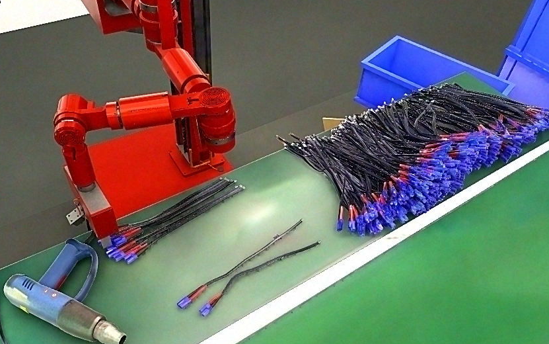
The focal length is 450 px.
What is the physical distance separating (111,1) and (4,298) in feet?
2.44

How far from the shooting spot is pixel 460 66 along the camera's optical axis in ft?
6.13

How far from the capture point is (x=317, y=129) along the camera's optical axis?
2576 mm

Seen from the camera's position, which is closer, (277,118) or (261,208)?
(261,208)

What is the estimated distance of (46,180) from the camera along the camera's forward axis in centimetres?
215.7

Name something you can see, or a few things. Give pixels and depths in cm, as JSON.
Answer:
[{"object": "blue heat gun", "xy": [63, 311], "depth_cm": 83.8}]

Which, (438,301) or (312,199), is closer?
(438,301)

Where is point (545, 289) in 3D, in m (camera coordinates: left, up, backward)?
(-0.622, -0.270, -1.049)

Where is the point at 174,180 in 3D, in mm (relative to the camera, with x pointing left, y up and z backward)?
(413, -37, -1855)

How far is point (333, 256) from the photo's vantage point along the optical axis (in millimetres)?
1060

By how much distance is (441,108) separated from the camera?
147.7 cm

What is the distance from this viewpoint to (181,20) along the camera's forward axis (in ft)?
4.68

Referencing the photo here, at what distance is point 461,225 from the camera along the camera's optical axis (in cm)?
116.7

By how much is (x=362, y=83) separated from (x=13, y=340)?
4.975 feet

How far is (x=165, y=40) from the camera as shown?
1.03 meters

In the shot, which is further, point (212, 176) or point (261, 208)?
point (212, 176)

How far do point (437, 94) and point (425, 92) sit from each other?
0.141ft

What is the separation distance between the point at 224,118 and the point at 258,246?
0.35m
